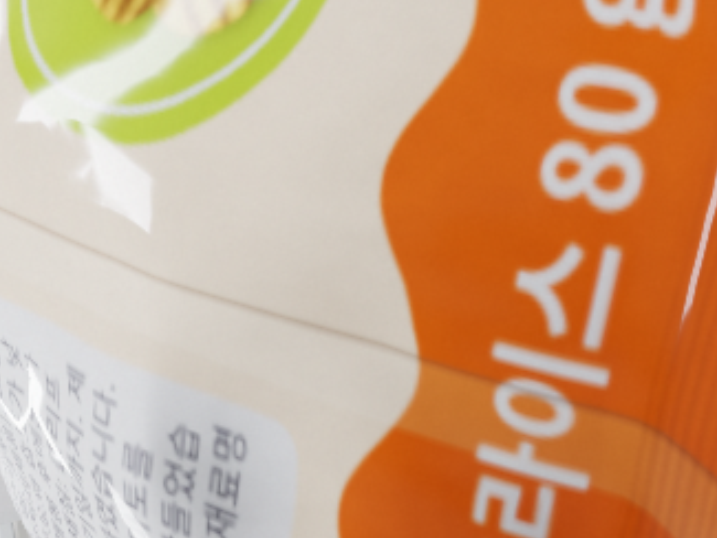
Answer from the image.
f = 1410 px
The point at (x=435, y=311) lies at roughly 10 cm from the camera.
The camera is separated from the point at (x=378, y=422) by 10 cm.
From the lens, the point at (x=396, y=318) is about 10 cm away.
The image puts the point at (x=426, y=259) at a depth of 10 cm.
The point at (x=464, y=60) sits 9 cm from the camera.
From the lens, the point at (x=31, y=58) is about 13 cm away.
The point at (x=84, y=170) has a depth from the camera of 12 cm.
